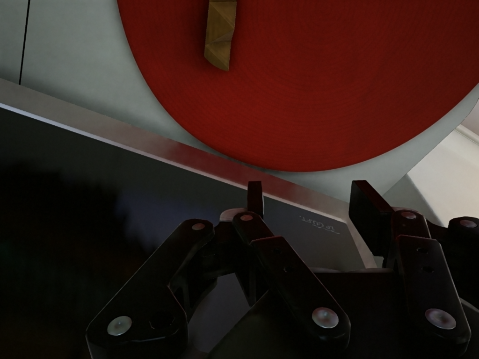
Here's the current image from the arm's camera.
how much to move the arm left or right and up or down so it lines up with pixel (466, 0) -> 16.2 cm to the right / 11.1 cm up
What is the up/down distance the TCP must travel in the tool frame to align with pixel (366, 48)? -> 7.1 cm up
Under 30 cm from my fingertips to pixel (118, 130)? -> yes
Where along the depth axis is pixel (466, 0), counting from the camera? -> 28.6 cm
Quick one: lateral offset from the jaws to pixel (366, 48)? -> 8.2 cm to the right
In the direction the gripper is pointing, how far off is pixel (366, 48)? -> 18.4 cm
